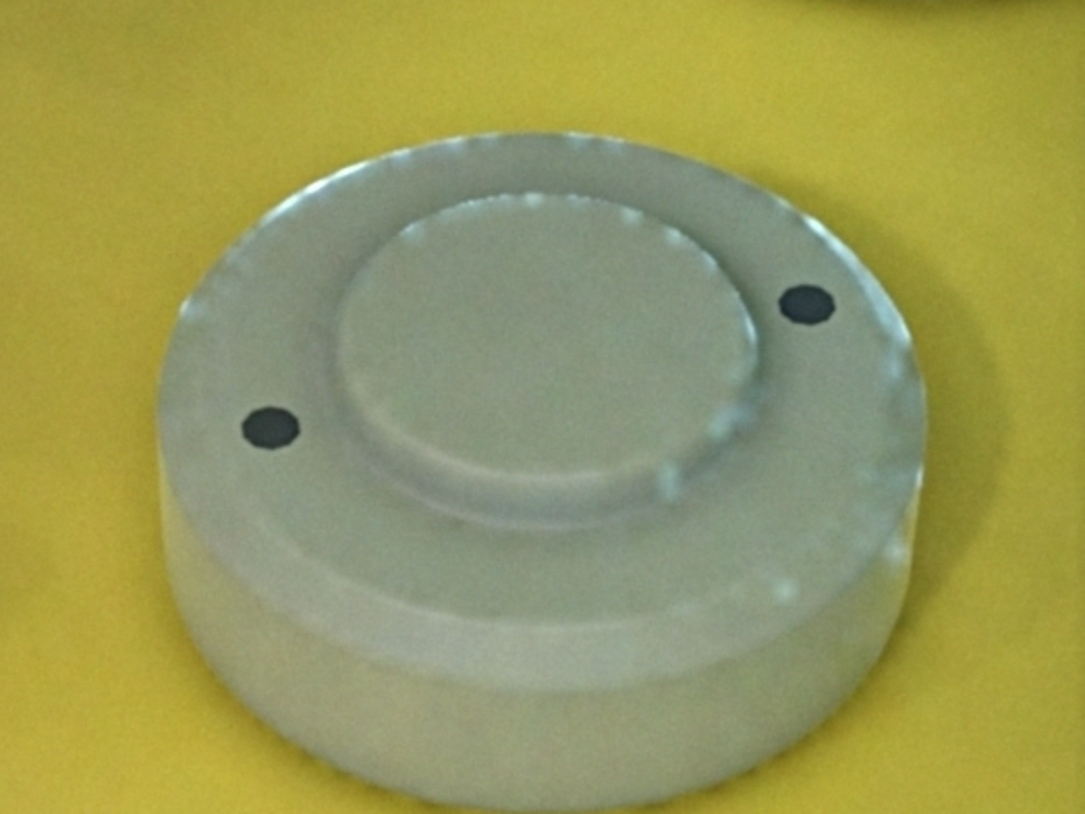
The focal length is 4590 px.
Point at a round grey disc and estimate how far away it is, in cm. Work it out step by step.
Location: (420, 567)
Opposite edges: (159, 474), (921, 474)
Size in pixels = 921 - 159 = 762 px
Actual size: about 8.9 cm
Depth = focal length * actual size / size in pixels = 4590 * 8.9 / 762 = 53.6 cm
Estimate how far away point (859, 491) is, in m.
0.531
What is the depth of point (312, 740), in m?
0.537
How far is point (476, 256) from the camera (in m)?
0.548
